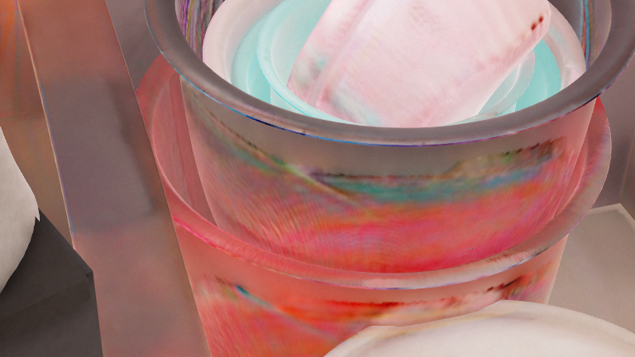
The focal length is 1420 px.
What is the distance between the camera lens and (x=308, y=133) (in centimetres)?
98.7

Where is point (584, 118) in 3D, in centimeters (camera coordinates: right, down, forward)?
(20.8, -4.7, 110.4)

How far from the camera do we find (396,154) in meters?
1.014

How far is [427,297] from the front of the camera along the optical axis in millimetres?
1125

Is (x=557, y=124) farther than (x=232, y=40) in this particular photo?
No

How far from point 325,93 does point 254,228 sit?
0.124m

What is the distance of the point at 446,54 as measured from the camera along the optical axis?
1066mm

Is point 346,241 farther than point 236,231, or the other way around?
point 236,231

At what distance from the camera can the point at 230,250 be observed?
1.111 metres

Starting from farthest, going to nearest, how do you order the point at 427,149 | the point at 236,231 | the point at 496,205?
the point at 236,231 > the point at 496,205 > the point at 427,149

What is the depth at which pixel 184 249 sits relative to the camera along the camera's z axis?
3.952 ft

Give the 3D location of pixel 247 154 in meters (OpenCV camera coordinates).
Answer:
(-0.052, -0.018, 1.066)

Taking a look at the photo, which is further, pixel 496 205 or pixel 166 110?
pixel 166 110

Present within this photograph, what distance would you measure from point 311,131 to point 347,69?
5.67 inches

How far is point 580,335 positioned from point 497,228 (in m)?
0.113

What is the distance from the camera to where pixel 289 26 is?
1.222 m

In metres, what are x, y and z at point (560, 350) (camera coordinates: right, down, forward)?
(0.187, 0.133, 1.098)

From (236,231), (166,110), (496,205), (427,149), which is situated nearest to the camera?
(427,149)

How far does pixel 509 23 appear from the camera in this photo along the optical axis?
3.471 ft

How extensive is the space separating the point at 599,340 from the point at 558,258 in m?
0.119

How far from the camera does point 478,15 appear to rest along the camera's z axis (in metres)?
1.051

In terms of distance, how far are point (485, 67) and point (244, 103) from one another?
0.188m

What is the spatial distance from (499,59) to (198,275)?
0.326 meters
